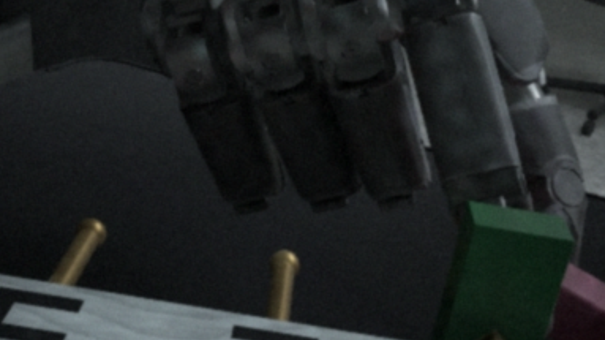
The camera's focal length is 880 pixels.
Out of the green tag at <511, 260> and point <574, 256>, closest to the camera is the green tag at <511, 260>.
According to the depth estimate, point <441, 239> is 38 cm from the camera.
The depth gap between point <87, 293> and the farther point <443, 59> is 4 cm.
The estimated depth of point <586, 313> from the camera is 23 cm.
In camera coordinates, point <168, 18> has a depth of 22 cm.
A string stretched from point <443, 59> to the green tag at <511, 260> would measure 5 cm.
